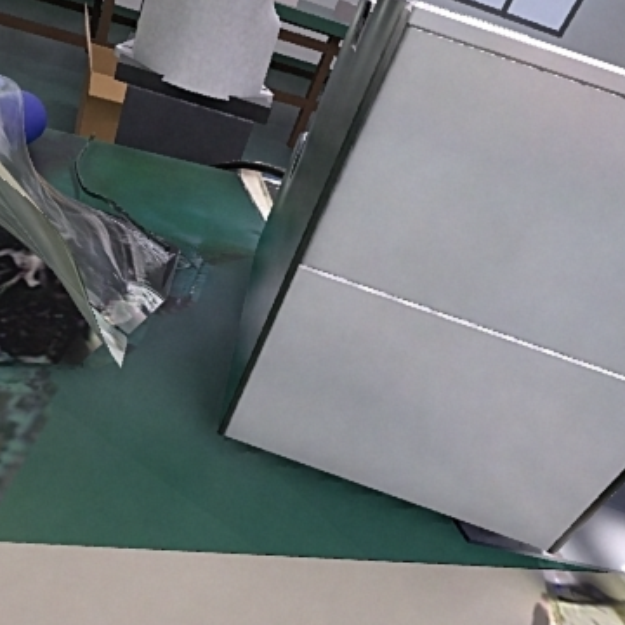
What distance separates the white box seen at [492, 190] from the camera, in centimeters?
17.3
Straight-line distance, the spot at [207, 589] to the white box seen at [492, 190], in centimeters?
13.4
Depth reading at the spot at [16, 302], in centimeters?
21.9
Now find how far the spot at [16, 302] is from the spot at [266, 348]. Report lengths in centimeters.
10.6
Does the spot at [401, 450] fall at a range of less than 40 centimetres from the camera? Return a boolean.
true
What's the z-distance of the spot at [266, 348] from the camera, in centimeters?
19.6
